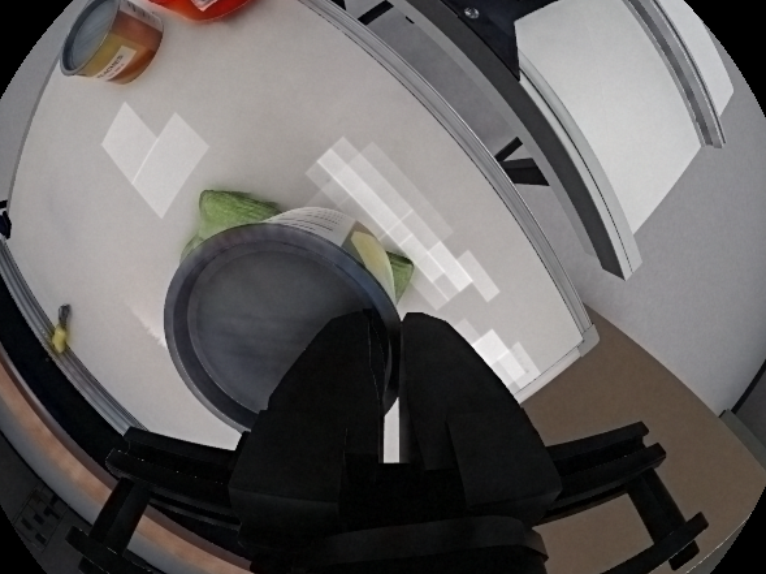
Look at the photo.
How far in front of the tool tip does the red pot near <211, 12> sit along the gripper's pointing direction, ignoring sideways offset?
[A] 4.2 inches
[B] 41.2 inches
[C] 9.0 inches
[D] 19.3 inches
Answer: A
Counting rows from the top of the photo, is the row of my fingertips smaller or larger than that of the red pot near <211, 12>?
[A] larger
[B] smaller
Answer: A
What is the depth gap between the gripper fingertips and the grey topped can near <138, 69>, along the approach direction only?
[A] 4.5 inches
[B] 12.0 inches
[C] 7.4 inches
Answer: A
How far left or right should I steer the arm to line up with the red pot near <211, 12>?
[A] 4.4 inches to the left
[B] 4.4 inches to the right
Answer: A
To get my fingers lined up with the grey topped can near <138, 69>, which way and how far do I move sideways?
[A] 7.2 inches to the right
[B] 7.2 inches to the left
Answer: B
